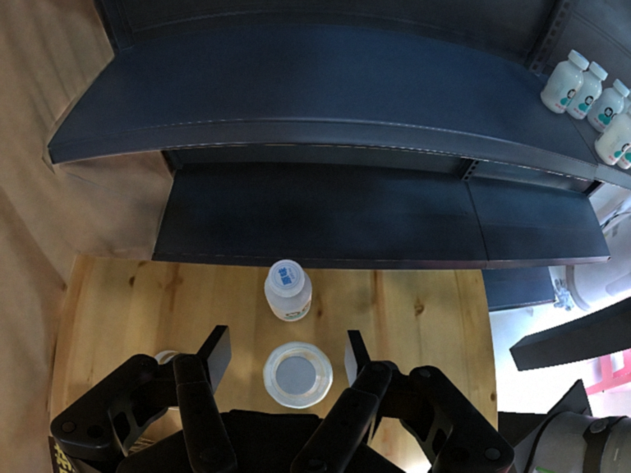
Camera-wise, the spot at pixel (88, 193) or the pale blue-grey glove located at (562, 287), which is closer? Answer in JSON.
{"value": "spot at pixel (88, 193)"}

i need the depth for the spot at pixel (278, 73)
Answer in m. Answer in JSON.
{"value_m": 0.347}

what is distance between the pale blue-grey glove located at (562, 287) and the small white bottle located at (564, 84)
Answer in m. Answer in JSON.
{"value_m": 1.455}

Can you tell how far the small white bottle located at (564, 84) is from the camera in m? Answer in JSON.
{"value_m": 0.315}

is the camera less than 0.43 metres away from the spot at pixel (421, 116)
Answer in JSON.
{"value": true}

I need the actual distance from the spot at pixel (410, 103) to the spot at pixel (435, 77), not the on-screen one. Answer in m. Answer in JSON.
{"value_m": 0.105}

